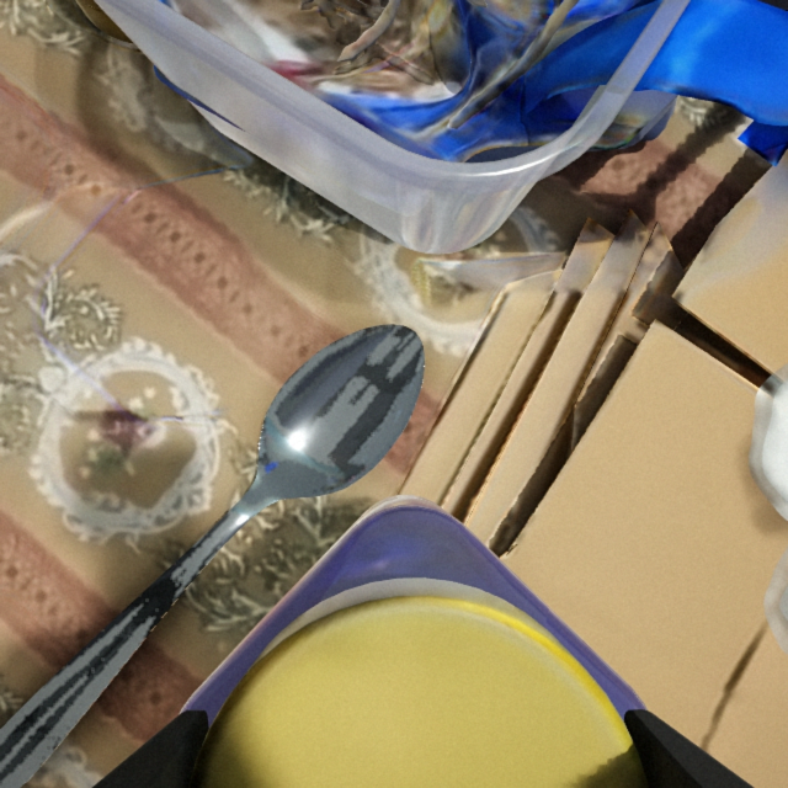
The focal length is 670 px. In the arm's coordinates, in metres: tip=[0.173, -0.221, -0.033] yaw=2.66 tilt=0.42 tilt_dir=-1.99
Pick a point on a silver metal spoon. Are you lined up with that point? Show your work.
Silver metal spoon: at (301, 443)
Where the gripper would land: (415, 717)
Offset right in the picture ≈ -0.037 m
Offset up in the picture ≈ 0.047 m
Picture right, in the arm's axes = (cos(yaw), sin(yaw)) = (cos(2.66), sin(2.66)) = (-0.886, 0.463)
Picture up, in the arm's axes = (-sin(yaw), cos(yaw)) = (-0.463, -0.886)
Move = offset right × picture right + offset up × picture up = -0.037 × (-0.886, 0.463) + 0.047 × (-0.463, -0.886) = (0.011, -0.059) m
Goal = tip + move = (0.173, -0.221) + (0.011, -0.059) = (0.184, -0.280) m
Distance to move = √(0.011² + (-0.059)²) = 0.060 m
Lined up (within 0.02 m)? 0.060 ≥ 0.02, so no
